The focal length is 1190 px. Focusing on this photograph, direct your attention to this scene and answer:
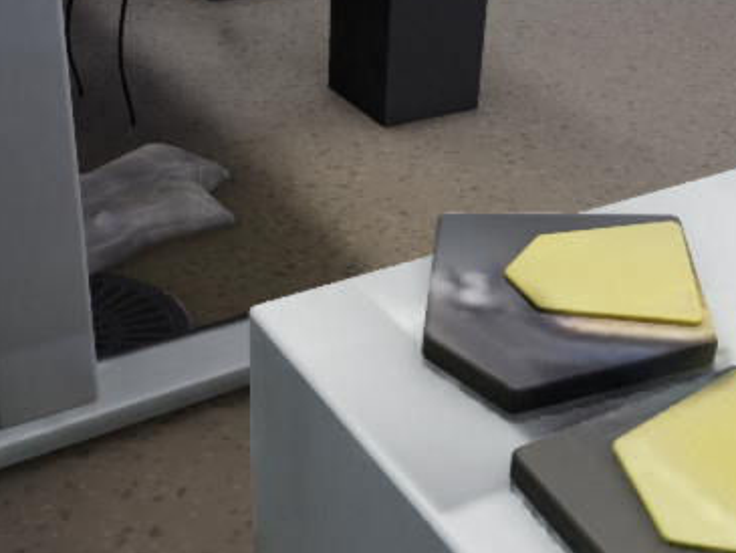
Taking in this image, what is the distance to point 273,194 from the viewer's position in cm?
130.4

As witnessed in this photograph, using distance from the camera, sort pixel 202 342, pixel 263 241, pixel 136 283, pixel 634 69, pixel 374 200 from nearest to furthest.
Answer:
pixel 202 342
pixel 136 283
pixel 263 241
pixel 374 200
pixel 634 69

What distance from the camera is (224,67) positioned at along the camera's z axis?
160.5 cm

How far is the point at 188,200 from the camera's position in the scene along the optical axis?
48.40 inches

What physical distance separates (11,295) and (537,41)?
1088 millimetres

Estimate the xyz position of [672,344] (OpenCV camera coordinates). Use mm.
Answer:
(150, 33, 582)

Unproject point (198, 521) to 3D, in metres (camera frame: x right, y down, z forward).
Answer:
(-0.122, 0.177, 0.874)

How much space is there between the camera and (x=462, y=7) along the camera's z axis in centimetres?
143.2

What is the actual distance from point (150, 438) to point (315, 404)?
409mm

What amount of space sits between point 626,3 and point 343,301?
4.697ft

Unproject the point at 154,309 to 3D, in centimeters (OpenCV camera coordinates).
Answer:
(-19.4, 3.0, 110.2)

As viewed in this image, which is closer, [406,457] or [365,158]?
[406,457]

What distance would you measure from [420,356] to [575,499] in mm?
135

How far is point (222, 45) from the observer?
65.88 inches

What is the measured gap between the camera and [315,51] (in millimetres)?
1671

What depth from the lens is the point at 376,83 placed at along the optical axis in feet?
4.757

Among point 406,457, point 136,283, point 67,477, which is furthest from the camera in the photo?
point 136,283

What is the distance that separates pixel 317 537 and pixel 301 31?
48.31 inches

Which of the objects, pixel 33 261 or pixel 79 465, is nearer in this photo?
pixel 33 261

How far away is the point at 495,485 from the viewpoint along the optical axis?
51.3 centimetres

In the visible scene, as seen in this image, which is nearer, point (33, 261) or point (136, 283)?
point (33, 261)

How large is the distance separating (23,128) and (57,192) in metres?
0.055

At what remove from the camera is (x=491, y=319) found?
595 millimetres
